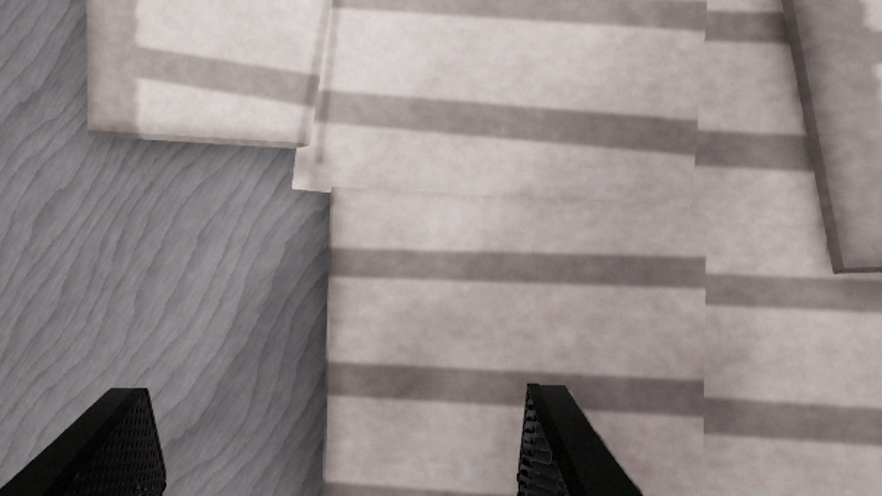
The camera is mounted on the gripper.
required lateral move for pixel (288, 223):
left
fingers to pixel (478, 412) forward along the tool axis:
1.0 inches
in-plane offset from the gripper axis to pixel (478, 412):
right by 1.0 inches; down by 0.8 inches
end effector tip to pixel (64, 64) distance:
4.7 inches
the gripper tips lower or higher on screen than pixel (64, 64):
lower
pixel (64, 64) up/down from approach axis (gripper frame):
up by 1.6 inches
